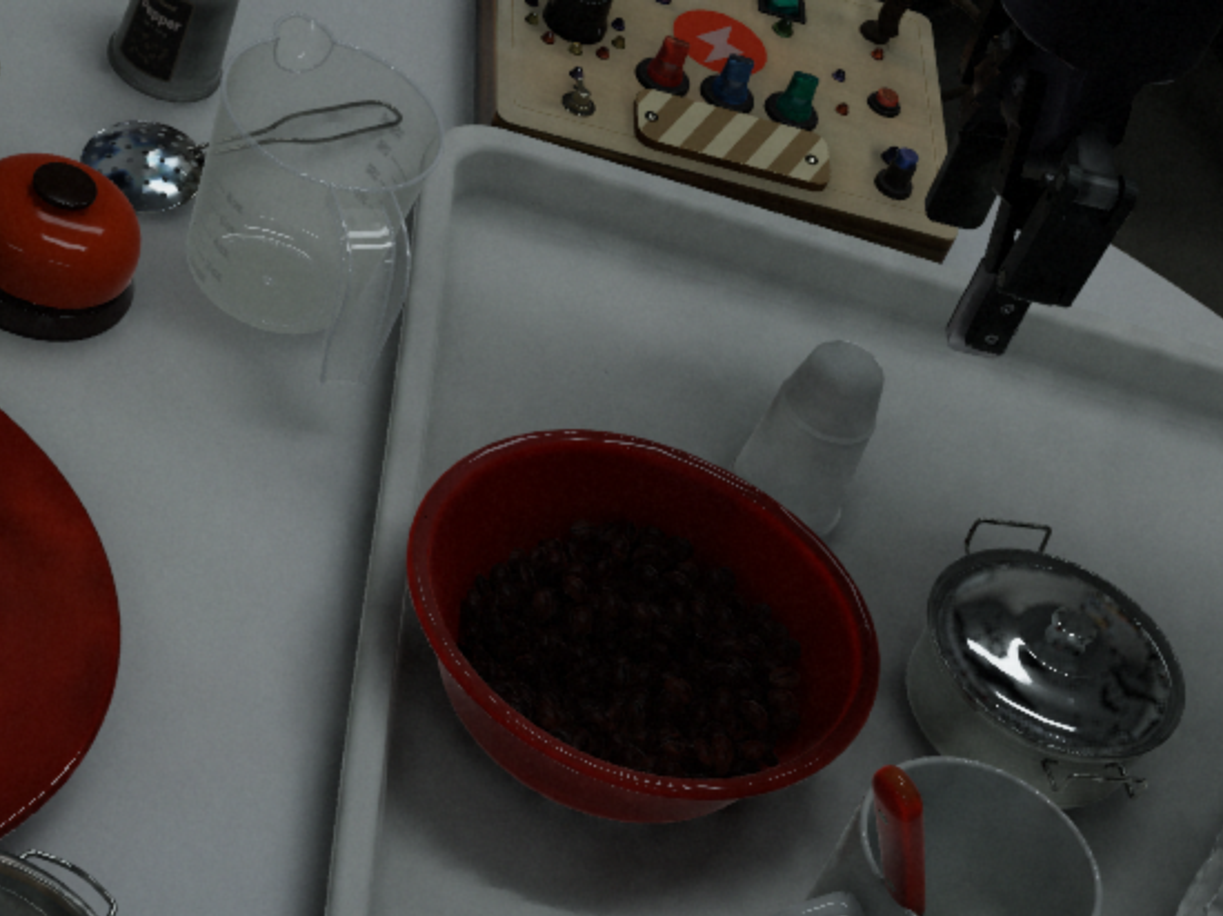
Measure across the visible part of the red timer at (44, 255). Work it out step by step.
Physical size ≈ 6.5 cm
Edges: (21, 335), (73, 160)
Size in pixels = √((73 - 21)² + (335 - 160)²) = 183 px
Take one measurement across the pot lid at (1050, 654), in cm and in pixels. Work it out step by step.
Physical size ≈ 9.4 cm
Edges: (936, 597), (1173, 716)
Size in pixels = √((1173 - 936)² + (716 - 597)²) = 265 px
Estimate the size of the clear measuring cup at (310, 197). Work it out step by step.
Physical size ≈ 10.8 cm
Edges: (275, 330), (351, 44)
Size in pixels = √((351 - 275)² + (330 - 44)²) = 296 px
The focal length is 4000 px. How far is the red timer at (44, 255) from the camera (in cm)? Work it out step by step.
Distance from the camera = focal length × physical size / size in pixels = 4000 × 6.5 / 183 = 142.1 cm
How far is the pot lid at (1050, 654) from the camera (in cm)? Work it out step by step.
Distance from the camera = focal length × physical size / size in pixels = 4000 × 9.4 / 265 = 141.9 cm
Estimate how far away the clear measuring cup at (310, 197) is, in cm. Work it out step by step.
Distance from the camera = focal length × physical size / size in pixels = 4000 × 10.8 / 296 = 145.9 cm
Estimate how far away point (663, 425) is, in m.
1.484
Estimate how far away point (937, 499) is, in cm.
150.9
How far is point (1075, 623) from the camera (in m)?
1.398
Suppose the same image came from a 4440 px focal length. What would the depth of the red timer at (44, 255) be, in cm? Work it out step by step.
Distance from the camera = focal length × physical size / size in pixels = 4440 × 6.5 / 183 = 157.7 cm
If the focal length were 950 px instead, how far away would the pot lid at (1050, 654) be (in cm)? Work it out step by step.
Distance from the camera = focal length × physical size / size in pixels = 950 × 9.4 / 265 = 33.7 cm
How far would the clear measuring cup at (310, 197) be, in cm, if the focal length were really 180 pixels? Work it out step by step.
Distance from the camera = focal length × physical size / size in pixels = 180 × 10.8 / 296 = 6.6 cm
